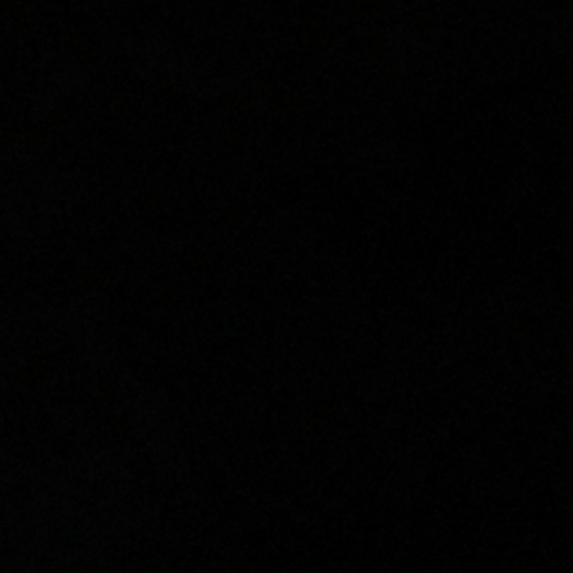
nearest pick (point 246,455, point 381,135): point 246,455
distance from camera to point 313,222 (centimetres): 9
closer: point 544,78 or point 182,291: point 182,291
camera range to point 165,285 (centimetres): 8
